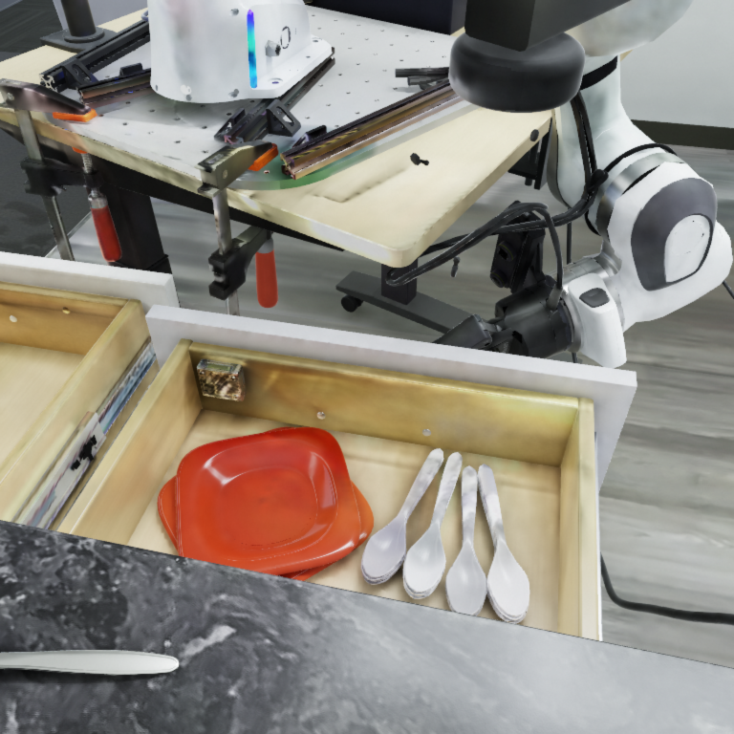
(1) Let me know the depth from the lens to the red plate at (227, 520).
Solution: 59.7 cm
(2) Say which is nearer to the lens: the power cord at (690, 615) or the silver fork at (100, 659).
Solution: the silver fork
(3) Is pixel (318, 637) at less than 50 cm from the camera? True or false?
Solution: true
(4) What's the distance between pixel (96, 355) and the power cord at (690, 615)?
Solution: 55.4 cm
